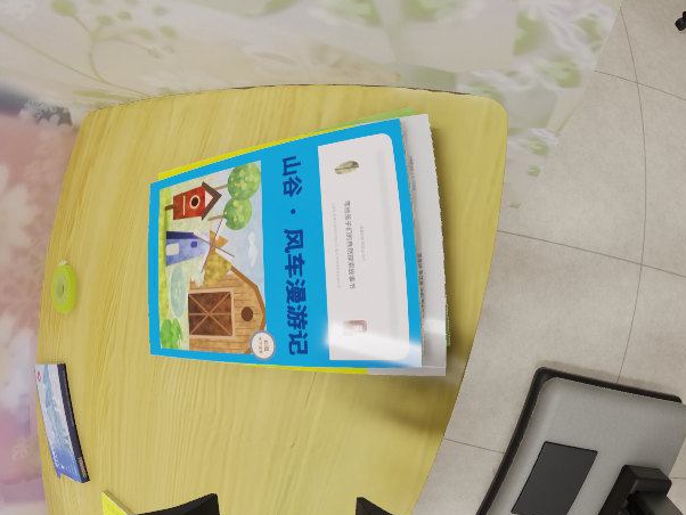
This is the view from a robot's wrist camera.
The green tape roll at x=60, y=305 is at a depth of 37.8 centimetres.
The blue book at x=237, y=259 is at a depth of 24.1 centimetres.
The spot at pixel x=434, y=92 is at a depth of 25.4 centimetres.
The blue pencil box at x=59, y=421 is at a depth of 35.8 centimetres.
